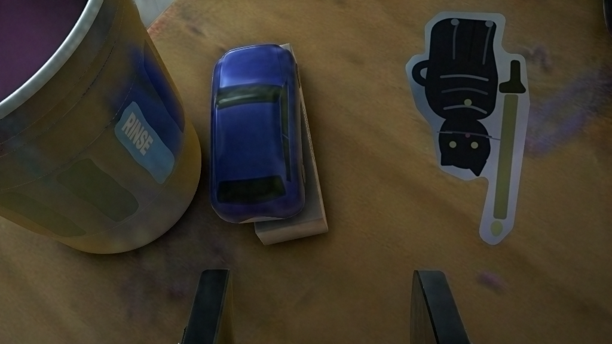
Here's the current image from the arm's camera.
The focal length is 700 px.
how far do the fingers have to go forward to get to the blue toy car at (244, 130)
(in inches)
3.3 inches

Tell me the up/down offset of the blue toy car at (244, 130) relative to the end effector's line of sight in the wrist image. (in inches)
0.6 inches up

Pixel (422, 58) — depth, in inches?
11.0 inches

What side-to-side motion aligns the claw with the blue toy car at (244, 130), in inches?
1.0 inches to the left

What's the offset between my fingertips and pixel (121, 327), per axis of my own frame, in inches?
2.8 inches to the left / 2.2 inches down / 3.0 inches forward

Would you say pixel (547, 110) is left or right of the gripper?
Right

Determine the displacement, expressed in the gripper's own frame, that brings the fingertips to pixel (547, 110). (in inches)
3.4 inches to the right / 0.6 inches up / 4.3 inches forward

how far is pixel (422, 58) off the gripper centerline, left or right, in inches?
1.6 inches to the right

